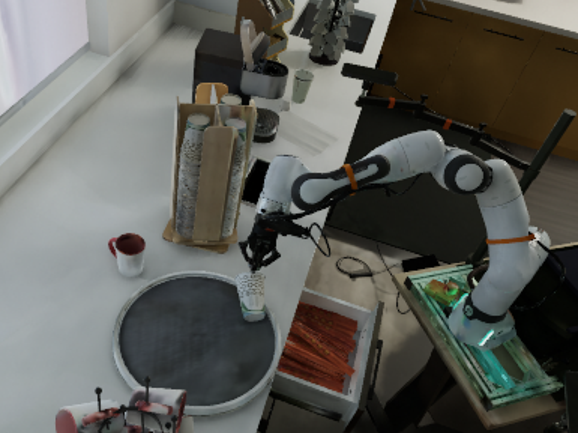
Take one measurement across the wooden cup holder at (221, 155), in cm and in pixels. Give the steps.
Actual span ≈ 50.7 cm
Opposite edges: (202, 249), (218, 83)
Apparent span = √((218 - 202)² + (249 - 83)²) = 167 px
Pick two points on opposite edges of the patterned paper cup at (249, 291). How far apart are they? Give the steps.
Actual span ≈ 14.0 cm
Opposite edges: (249, 272), (249, 321)
Apparent span = 321 - 272 = 49 px
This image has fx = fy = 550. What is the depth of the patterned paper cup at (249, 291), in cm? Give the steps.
Distance = focal length · actual span / apparent span = 550 · 14.0 / 49 = 157.1 cm
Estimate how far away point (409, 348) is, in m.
2.688
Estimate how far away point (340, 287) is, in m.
2.895
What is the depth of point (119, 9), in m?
2.253
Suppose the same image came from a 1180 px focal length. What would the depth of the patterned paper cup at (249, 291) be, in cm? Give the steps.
Distance = focal length · actual span / apparent span = 1180 · 14.0 / 49 = 337.1 cm
